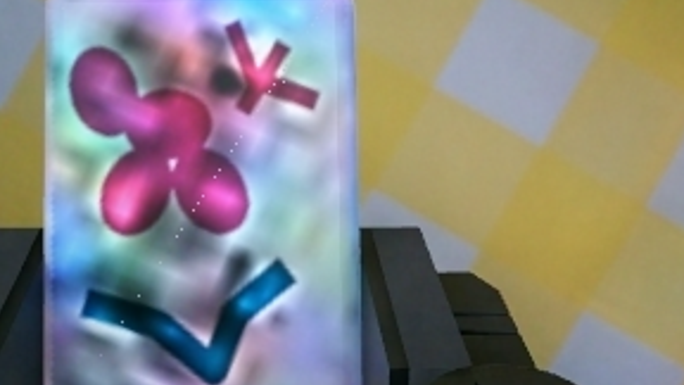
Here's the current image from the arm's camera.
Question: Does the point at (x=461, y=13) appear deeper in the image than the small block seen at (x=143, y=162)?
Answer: yes

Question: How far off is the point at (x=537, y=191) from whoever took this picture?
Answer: Along the camera's viewing axis, the point at (x=537, y=191) is 315 mm out.

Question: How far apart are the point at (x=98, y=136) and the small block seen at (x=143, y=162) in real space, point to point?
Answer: The actual distance between the point at (x=98, y=136) and the small block seen at (x=143, y=162) is close to 5 mm.

